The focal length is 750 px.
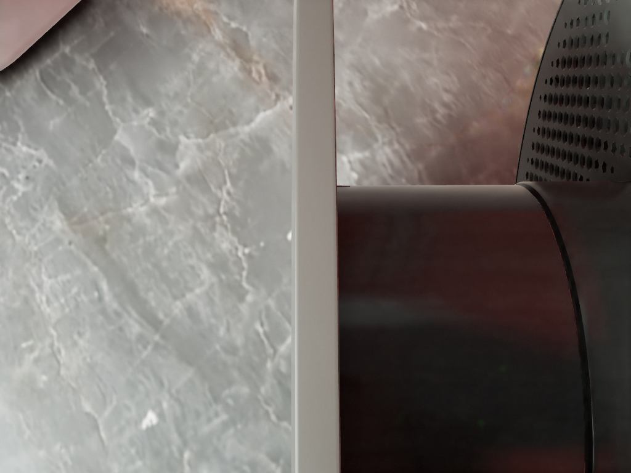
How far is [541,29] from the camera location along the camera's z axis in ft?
0.947

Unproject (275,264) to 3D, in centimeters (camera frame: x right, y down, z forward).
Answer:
(-1.4, 1.0, 26.6)

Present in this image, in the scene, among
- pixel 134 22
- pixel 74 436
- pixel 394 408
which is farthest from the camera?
pixel 134 22

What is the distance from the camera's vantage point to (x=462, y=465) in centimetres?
10.9

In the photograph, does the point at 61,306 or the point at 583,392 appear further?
the point at 61,306

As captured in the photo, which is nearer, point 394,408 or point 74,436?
point 394,408

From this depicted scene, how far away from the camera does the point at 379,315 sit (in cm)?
11.4

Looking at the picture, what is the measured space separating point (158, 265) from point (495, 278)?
0.172m

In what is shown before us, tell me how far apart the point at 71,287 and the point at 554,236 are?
0.191 meters

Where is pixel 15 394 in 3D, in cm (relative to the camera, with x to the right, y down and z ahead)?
(-10.2, 5.4, 25.6)

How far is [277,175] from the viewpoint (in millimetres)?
275

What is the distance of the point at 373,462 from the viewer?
0.359 feet

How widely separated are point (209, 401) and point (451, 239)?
154 mm

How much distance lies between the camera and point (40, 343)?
260 mm

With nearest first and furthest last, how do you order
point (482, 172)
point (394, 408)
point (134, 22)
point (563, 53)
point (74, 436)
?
point (394, 408) < point (563, 53) < point (74, 436) < point (482, 172) < point (134, 22)

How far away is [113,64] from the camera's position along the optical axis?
0.289 metres

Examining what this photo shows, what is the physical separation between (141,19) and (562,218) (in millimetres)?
217

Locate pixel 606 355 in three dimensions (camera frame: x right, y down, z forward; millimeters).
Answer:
(43, 17, 111)

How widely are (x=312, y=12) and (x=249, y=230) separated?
0.208m

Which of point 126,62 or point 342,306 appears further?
point 126,62

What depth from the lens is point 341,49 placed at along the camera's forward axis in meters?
0.288

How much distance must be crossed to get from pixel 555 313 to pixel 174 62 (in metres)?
0.212

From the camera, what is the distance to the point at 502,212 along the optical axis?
0.128 meters
